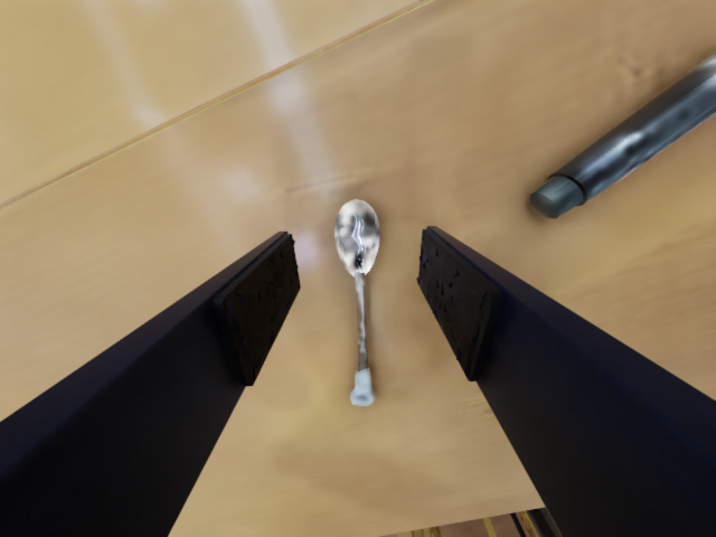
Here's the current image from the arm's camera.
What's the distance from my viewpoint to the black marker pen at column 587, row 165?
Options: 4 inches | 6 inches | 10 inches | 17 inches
4 inches
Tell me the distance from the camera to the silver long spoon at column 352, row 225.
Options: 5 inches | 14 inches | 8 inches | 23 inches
5 inches
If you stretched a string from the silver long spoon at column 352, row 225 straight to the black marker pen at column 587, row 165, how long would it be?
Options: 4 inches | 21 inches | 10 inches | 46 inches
4 inches
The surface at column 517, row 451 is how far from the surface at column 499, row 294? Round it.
1 inch
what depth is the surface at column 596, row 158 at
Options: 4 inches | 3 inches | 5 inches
4 inches
